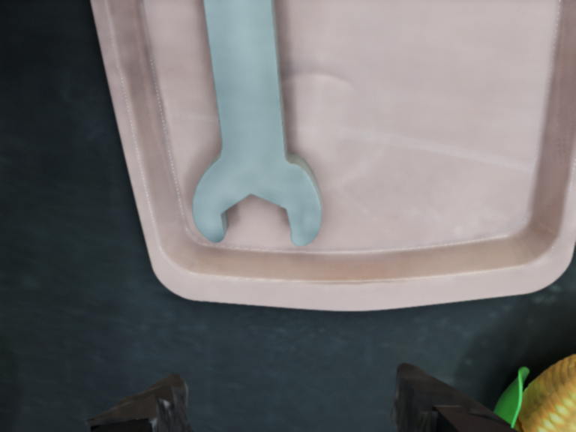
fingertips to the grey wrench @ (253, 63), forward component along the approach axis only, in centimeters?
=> 4.8
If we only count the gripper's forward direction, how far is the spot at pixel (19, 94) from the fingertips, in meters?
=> 0.071
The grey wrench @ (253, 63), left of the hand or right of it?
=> left
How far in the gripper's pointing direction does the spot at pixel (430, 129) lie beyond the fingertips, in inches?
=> 2.3
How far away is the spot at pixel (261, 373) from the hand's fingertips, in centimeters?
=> 9.9
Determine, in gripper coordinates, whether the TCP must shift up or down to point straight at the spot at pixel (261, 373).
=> down
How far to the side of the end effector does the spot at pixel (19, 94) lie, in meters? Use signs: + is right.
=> -0.095
